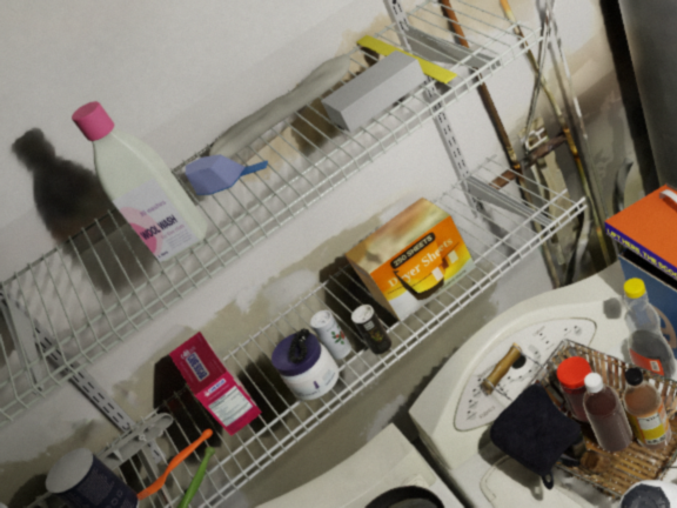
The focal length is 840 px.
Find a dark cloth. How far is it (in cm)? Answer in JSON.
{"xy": [531, 442], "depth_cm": 151.7}
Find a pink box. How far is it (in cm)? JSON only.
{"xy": [207, 362], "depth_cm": 146.7}
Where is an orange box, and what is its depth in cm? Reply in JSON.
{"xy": [423, 240], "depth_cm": 150.0}
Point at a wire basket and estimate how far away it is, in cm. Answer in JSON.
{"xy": [657, 466], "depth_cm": 151.0}
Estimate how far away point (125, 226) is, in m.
1.47
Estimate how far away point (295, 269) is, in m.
1.71
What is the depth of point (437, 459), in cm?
169.5
